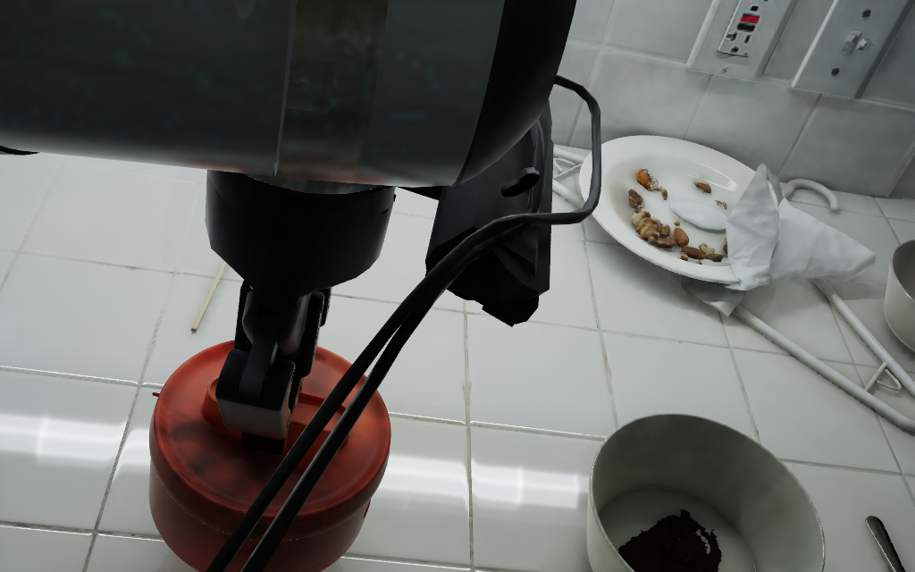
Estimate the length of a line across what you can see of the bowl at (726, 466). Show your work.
Actual span ≈ 13.6 cm
Opposite edges: (587, 492), (806, 492)
Span in the image = 806 - 587 = 219 px
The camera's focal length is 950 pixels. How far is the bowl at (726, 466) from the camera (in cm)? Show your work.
Depth = focal length * actual span / span in the image = 950 * 13.6 / 219 = 59.0 cm
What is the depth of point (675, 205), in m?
0.88
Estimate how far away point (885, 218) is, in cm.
97.0
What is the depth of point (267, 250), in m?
0.36
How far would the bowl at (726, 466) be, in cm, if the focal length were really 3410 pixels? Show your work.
Depth = focal length * actual span / span in the image = 3410 * 13.6 / 219 = 211.8 cm
